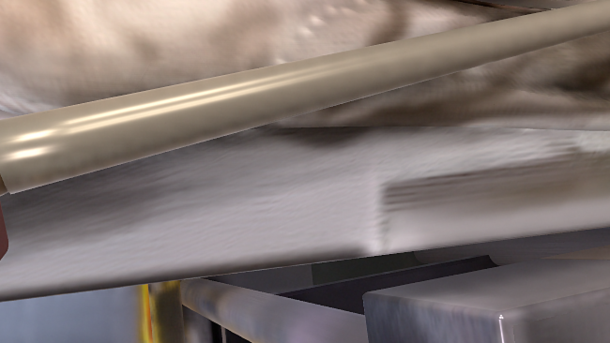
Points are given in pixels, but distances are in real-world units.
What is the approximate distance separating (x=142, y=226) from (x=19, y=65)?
0.161 ft

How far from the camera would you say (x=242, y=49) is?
190mm

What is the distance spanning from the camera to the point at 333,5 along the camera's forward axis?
0.660 ft

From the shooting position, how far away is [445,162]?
212 millimetres

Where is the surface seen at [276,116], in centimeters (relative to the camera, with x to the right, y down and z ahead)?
(-0.7, -1.3, 17.4)

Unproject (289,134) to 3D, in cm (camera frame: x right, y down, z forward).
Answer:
(-0.4, -1.0, 19.9)

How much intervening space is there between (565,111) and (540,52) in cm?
2.0

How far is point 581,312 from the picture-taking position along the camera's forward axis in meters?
0.148

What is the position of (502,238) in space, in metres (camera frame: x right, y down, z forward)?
(0.059, 0.020, 0.215)

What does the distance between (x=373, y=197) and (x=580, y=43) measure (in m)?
0.084

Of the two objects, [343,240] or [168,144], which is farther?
[343,240]

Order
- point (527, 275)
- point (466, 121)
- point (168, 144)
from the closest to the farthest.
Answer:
point (168, 144) < point (527, 275) < point (466, 121)

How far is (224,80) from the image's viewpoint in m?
0.170

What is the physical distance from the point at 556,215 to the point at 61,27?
150mm

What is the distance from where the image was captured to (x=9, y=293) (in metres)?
0.175

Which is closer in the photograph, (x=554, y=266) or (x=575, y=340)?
(x=575, y=340)

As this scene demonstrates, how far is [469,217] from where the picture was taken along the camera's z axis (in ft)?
0.696

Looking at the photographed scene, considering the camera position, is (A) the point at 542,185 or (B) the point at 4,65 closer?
(B) the point at 4,65

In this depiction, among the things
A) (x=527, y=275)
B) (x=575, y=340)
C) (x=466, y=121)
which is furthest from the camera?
(x=466, y=121)

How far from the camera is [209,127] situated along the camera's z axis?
16.8 centimetres

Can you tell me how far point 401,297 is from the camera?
189 millimetres

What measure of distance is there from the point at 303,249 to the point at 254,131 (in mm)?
35
